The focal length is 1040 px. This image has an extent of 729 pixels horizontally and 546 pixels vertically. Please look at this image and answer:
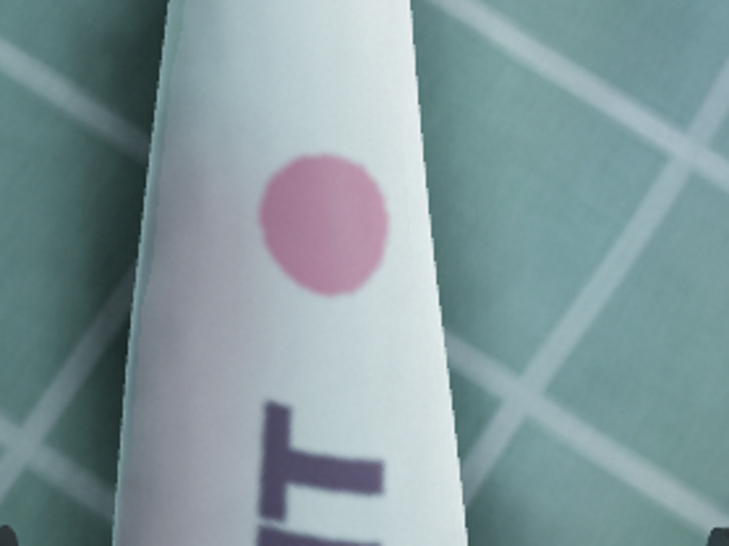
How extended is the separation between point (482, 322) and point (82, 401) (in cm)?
5.0

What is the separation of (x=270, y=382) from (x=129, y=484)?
0.02 m

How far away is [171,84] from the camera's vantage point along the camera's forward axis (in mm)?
111

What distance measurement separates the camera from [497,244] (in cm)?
12.9

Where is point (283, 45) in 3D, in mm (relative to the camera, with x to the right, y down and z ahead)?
(-8, -23, 106)

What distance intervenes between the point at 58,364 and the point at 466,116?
59 millimetres

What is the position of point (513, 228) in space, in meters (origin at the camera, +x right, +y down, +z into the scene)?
(0.019, -0.006, 0.130)

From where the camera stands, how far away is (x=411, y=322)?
0.11 metres

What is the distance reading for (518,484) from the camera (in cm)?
12.6

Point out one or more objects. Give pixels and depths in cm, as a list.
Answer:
- white toothpaste tube (314, 296): 10.6 cm

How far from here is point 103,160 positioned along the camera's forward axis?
0.13 metres

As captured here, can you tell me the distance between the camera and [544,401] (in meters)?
0.13

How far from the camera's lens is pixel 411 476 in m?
0.11

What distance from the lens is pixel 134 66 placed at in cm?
13.3
